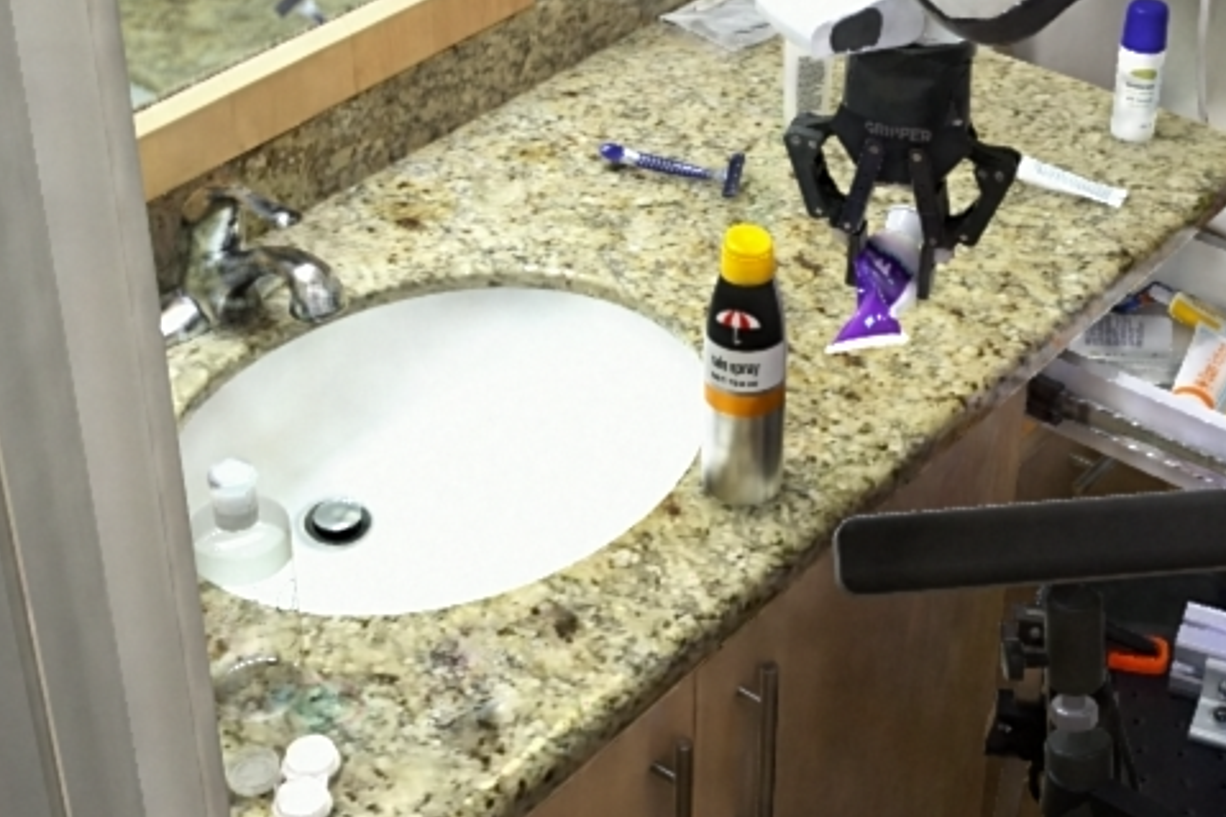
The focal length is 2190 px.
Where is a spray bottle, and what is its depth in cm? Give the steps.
Pixel: (748, 446)
Endpoints: (703, 387), (785, 389)
Size in pixels = sqrt((785 - 703)^2 + (389 - 387)^2) = 82 px
True size: about 5.2 cm
Distance = focal length * true size / size in pixels = 2190 * 5.2 / 82 = 138.9 cm
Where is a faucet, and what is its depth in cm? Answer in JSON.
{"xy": [316, 288], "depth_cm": 153.8}
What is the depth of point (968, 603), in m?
1.758
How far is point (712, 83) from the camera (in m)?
1.954
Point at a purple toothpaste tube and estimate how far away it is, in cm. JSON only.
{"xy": [868, 323], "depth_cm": 124.7}
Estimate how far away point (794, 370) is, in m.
1.578
